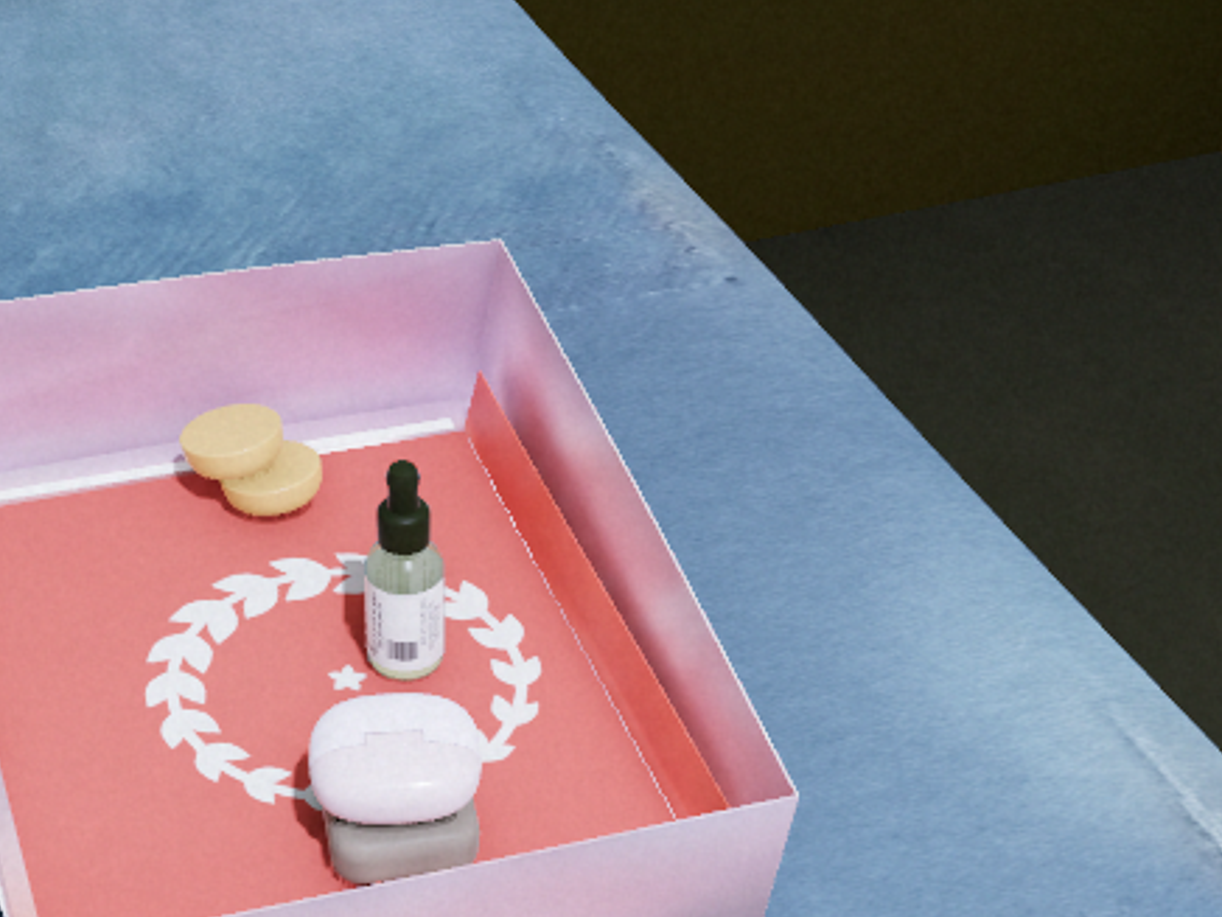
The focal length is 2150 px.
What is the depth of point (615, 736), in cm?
74.4
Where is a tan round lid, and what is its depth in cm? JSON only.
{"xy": [206, 444], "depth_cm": 80.0}
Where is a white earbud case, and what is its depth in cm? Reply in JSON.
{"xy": [360, 778], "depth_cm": 66.4}
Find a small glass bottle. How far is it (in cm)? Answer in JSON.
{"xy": [416, 637], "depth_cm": 73.9}
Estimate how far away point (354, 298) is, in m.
0.836
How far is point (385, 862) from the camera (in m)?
0.677
